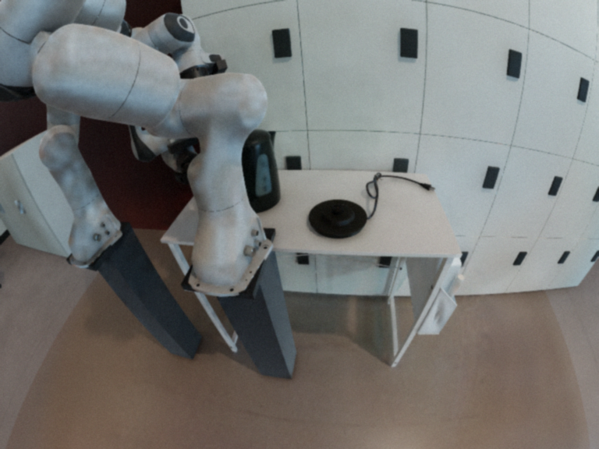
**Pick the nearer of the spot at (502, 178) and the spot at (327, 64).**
The spot at (327, 64)

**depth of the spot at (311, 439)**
Approximately 81.3cm

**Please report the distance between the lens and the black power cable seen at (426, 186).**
Approximately 76.6cm

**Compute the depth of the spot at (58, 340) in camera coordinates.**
Approximately 112.5cm

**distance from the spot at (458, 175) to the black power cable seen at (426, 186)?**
Approximately 20.7cm

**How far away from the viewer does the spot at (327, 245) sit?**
Approximately 61.7cm

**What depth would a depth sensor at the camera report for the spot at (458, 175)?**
Approximately 83.7cm

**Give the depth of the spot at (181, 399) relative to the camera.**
Approximately 95.1cm

